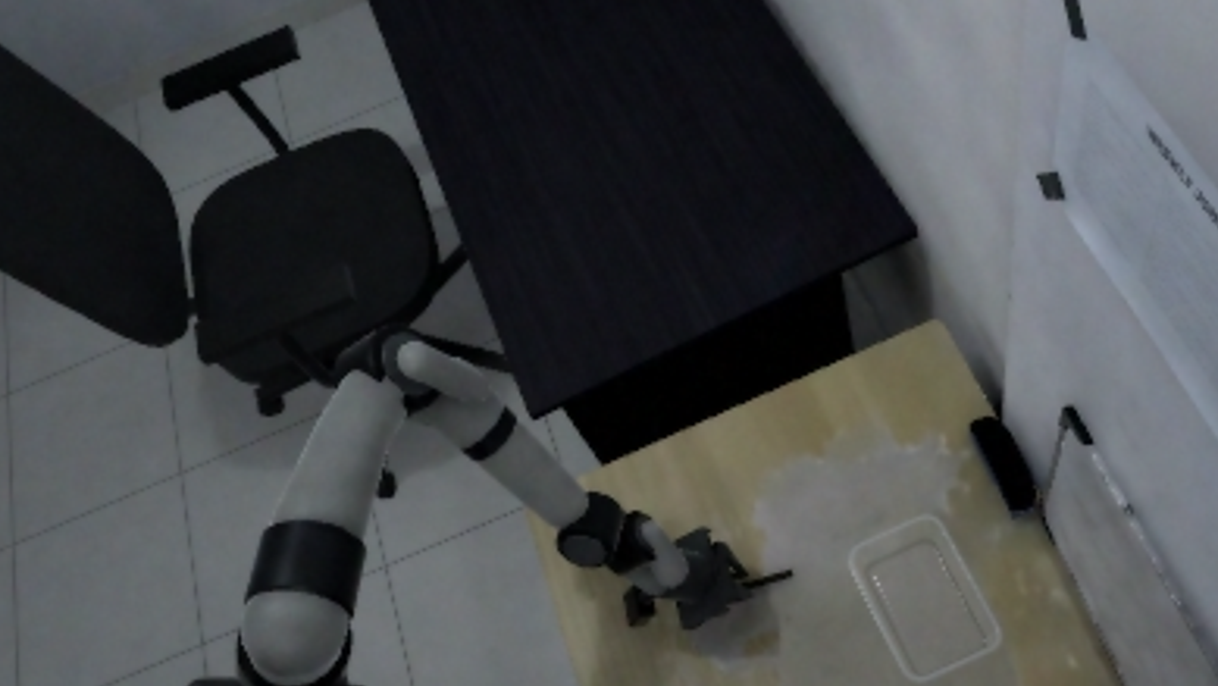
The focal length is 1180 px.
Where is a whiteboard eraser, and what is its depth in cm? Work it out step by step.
Pixel: (1003, 474)
Opposite edges: (981, 417), (1029, 513)
Size in the image = sqrt((1029 - 981)^2 + (513 - 417)^2) = 107 px
True size: about 12.7 cm
Depth = focal length * true size / size in the image = 1180 * 12.7 / 107 = 140.1 cm
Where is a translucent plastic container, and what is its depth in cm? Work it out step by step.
Pixel: (912, 618)
Opposite edges: (891, 529), (960, 667)
Size in the image = sqrt((960 - 891)^2 + (667 - 529)^2) = 154 px
True size: about 17.1 cm
Depth = focal length * true size / size in the image = 1180 * 17.1 / 154 = 131.0 cm
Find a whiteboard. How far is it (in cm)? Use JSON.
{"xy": [1084, 527], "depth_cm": 123.9}
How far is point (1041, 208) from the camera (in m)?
1.01
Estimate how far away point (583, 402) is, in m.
1.69
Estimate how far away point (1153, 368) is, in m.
0.90
